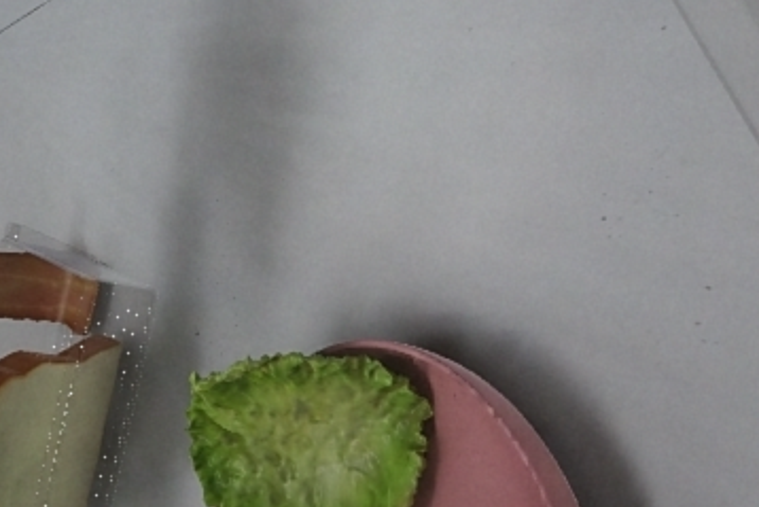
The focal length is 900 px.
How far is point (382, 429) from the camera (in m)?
0.380
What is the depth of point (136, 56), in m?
0.624
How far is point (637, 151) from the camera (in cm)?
33.3
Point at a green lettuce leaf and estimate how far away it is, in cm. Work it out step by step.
Location: (283, 421)
Opposite edges: (186, 409), (413, 497)
Span in the image = √((413 - 186)² + (497 - 409)²) = 243 px
Actual span ≈ 10.6 cm
Depth = focal length × actual span / span in the image = 900 × 10.6 / 243 = 39.3 cm
